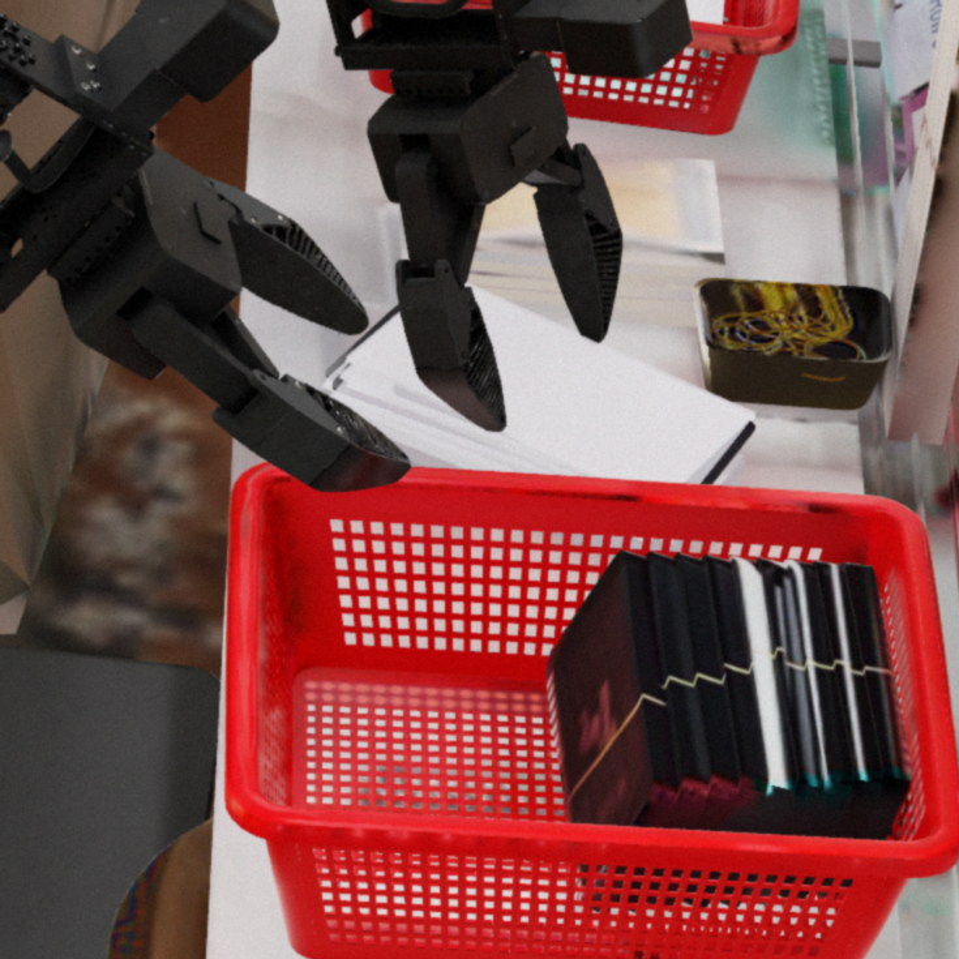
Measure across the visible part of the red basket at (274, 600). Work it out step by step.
True size ≈ 31.3 cm
Edges: (225, 706), (956, 744)
Apparent size = √((956 − 225)² + (744 − 706)²) = 732 px
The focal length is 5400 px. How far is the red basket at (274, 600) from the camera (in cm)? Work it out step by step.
Depth = focal length × true size ÷ apparent size = 5400 × 31.3 ÷ 732 = 230.9 cm
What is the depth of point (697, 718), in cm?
235.1
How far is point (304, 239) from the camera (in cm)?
226.8
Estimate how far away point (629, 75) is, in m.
2.409
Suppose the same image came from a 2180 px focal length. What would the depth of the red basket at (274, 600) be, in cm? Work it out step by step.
Depth = focal length × true size ÷ apparent size = 2180 × 31.3 ÷ 732 = 93.2 cm
